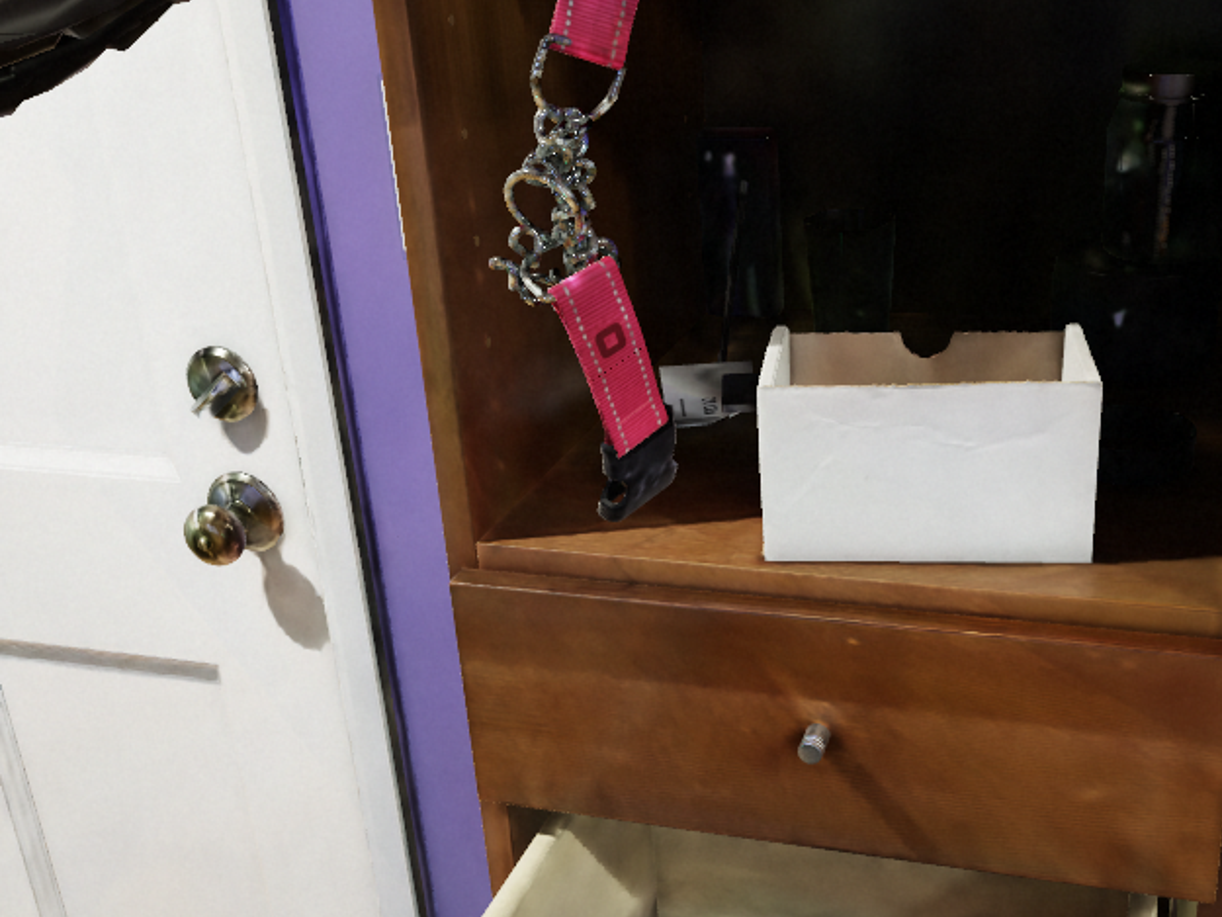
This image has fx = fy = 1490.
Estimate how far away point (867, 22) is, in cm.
92.1
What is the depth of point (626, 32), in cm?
48.6
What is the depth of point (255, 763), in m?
1.360
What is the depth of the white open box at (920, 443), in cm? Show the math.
Actual span ≈ 14.3 cm
Edges: (758, 443), (1098, 443)
Span in pixels = 1098 − 758 = 340 px
Depth = focal length × actual span / span in pixels = 1490 × 14.3 / 340 = 62.7 cm
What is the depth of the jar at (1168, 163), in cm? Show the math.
Actual span ≈ 11.3 cm
Edges: (1163, 263), (1174, 58)
Span in pixels = √((1174 − 1163)² + (263 − 58)²) = 205 px
Depth = focal length × actual span / span in pixels = 1490 × 11.3 / 205 = 82.1 cm
